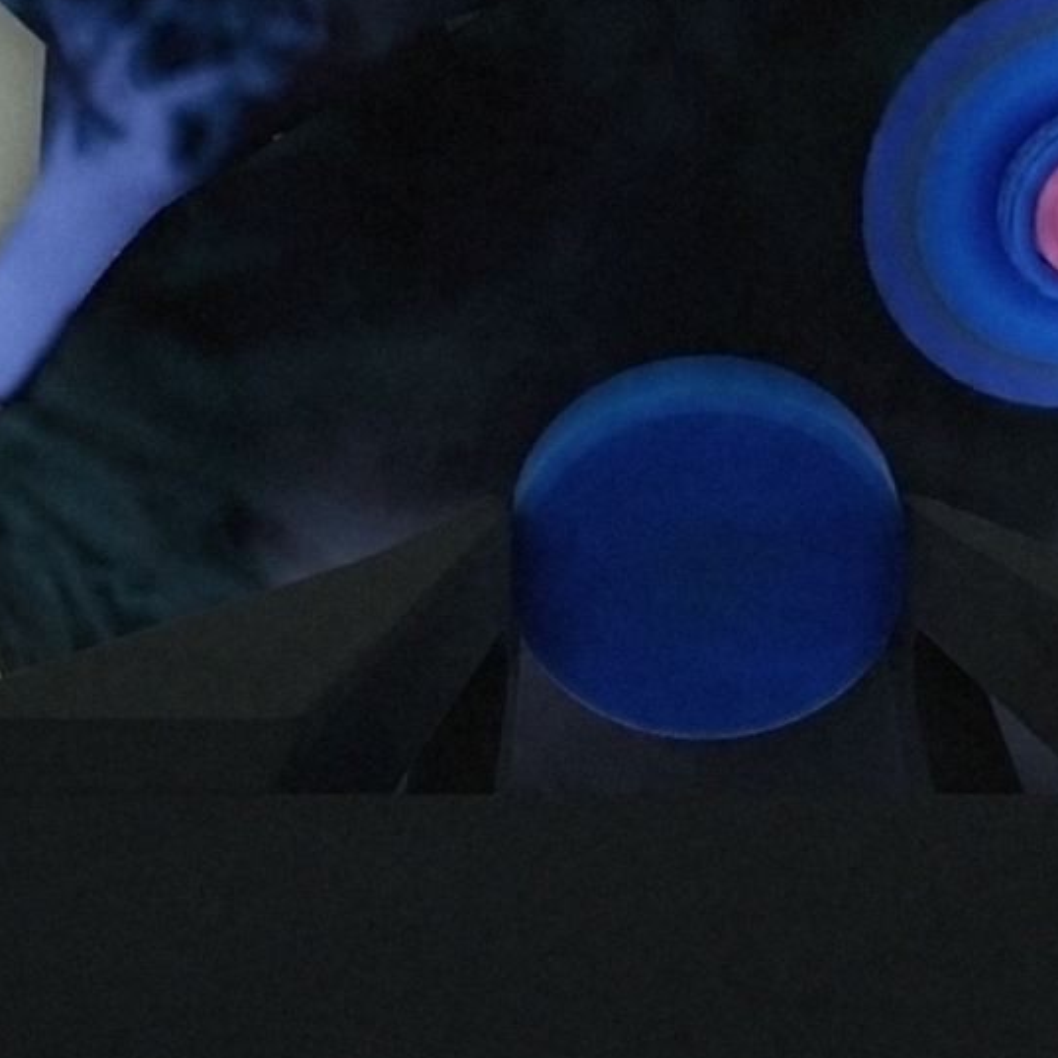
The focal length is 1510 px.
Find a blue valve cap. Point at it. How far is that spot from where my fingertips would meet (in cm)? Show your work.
Where the fingertips would meet: at (703, 557), depth: about 14.4 cm
Blue valve cap: at (710, 482), depth: about 13.1 cm
Ahead = object depth - fingertip depth = 13.1 - 14.4 = -1.3 cm
Right of the fingertips: about 0.0 cm
Down from the fingertips: about -0.8 cm
Total distance = sqrt(ahead^2 + right^2 + down^2) = sqrt((-1.3)^2 + 0.0^2 + (-0.8)^2) = 1.5 cm
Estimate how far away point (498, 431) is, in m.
0.17
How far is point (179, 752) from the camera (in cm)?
6.5
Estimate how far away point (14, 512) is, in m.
0.18
